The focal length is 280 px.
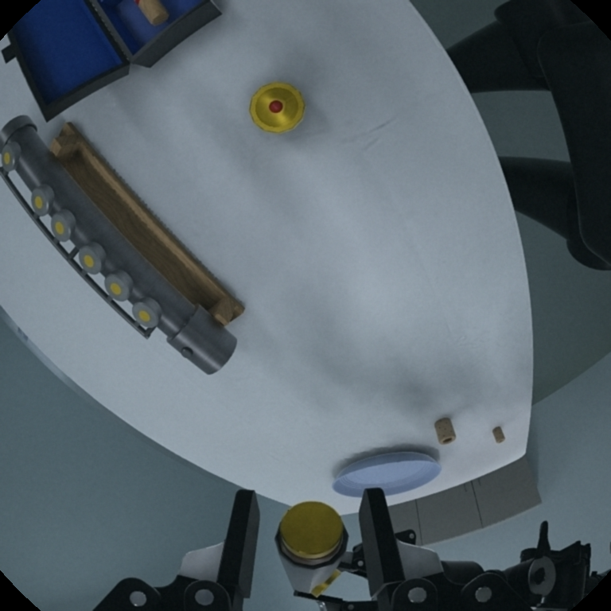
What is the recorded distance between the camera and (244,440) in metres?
0.37

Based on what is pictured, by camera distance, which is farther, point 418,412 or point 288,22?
point 418,412

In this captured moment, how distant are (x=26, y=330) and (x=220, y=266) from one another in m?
0.38

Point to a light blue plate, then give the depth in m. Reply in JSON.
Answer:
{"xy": [385, 473], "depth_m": 0.441}

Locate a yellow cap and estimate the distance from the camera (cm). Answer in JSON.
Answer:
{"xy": [287, 106], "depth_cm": 12.4}

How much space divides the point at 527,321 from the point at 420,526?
1852 mm

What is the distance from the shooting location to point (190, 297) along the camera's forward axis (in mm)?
220

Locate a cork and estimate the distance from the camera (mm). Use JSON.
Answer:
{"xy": [444, 426], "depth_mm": 320}

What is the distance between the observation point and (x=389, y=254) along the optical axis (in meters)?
0.20

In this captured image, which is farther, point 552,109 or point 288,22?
point 552,109

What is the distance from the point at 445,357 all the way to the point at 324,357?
0.13 meters

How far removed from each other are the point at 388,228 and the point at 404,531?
0.909 feet

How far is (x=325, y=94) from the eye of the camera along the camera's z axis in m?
0.14

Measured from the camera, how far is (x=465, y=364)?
10.64 inches

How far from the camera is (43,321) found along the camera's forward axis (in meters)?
0.26

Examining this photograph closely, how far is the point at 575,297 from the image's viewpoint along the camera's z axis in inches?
43.19

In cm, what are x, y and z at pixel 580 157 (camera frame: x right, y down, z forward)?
(27.5, -14.8, 15.1)

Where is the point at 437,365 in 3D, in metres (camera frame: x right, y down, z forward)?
(0.141, 0.064, 0.271)

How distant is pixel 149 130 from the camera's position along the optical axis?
0.15 m

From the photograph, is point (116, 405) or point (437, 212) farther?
point (116, 405)
